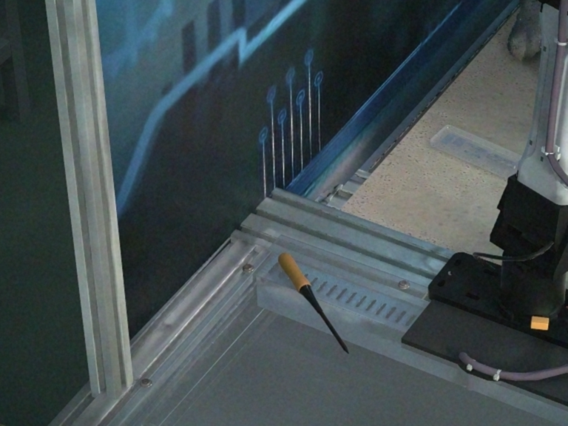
Prompt: Camera distance of the tan handled screwdriver at x=303, y=287? Answer in m. No need to be exact. Leave out the unit.
Response: 2.2

Prompt: How distant is the clear plastic box at x=474, y=147 from the spot at x=257, y=88? Answer in m. No need to be exact. Leave out the unit.
Response: 0.3

